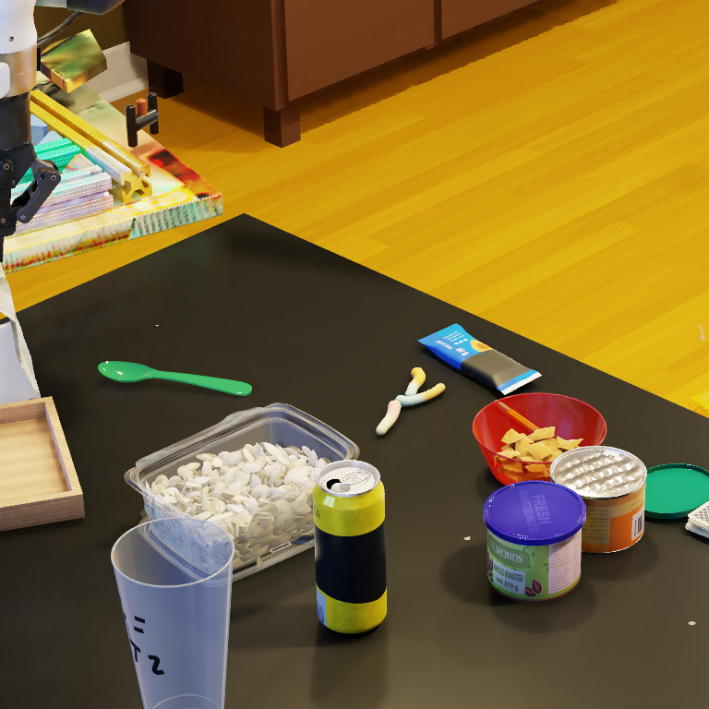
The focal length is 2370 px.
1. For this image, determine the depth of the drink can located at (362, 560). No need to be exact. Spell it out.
one hundred ninety-three centimetres
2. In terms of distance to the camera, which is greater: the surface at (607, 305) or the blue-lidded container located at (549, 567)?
the surface at (607, 305)
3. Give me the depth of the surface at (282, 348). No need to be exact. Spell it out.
two hundred forty centimetres
